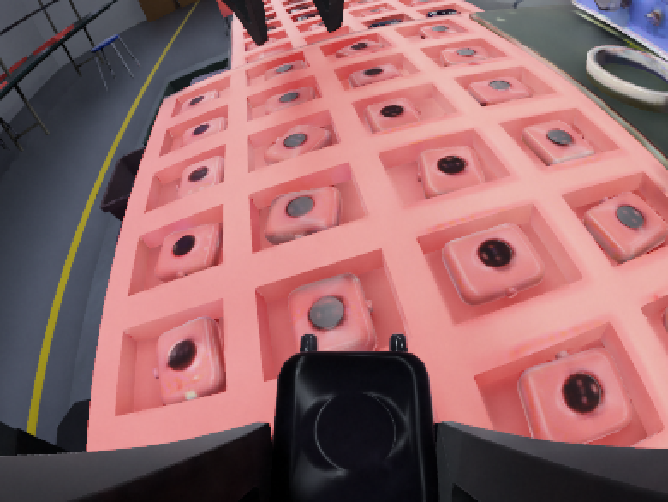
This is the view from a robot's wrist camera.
Relative to pixel [571, 343], pixel [369, 74] is further back by 16.9 centimeters.
Pixel [379, 370] appears at a camera distance of 8.3 centimeters.
The estimated distance from the black watch located at [353, 405] to pixel [257, 7] is 21.9 centimeters.
From where the picture was taken, the black watch located at [353, 405] is about 7.7 centimeters away.
Relative to the camera, pixel [172, 283] sits at a depth of 19.8 centimeters.
The range from the camera to pixel [257, 7] is 20.2 centimeters.
Pixel [256, 360] is at a depth of 15.7 centimeters.
The camera is separated from pixel [64, 286] by 153.5 centimeters.
